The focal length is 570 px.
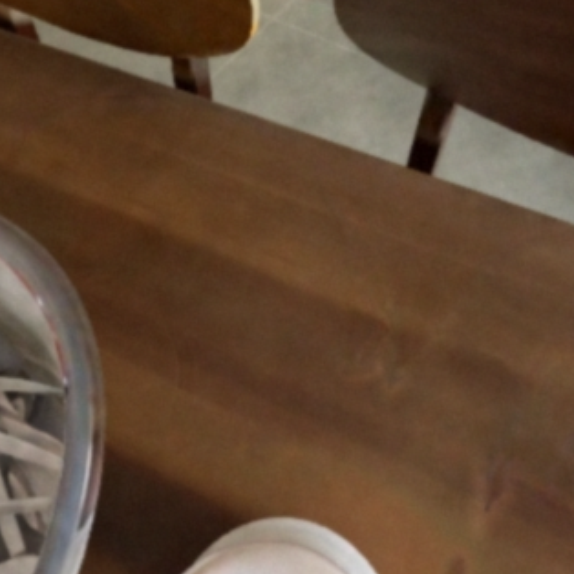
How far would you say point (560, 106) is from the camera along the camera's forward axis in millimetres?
457

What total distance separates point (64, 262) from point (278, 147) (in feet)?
0.617

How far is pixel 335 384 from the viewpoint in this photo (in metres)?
0.383

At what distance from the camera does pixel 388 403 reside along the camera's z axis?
0.377 meters

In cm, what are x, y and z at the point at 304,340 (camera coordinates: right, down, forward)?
(1.3, 3.1, 39.6)

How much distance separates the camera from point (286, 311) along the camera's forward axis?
0.405 metres

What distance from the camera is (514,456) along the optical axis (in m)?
0.361

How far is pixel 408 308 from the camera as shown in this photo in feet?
1.323

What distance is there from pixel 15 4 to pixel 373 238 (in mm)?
469

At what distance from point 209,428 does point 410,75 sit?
34.7 centimetres

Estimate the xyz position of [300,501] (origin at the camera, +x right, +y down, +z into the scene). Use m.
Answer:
(0.010, 0.117, 0.355)

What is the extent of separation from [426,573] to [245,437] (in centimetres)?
12.3

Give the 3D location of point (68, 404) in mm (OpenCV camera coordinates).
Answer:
(-92, 46, 261)

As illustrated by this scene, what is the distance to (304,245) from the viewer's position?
16.82 inches

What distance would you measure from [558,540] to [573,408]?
0.075 meters

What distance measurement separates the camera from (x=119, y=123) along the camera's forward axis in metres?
0.486

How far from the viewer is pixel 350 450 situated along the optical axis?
36.6 cm
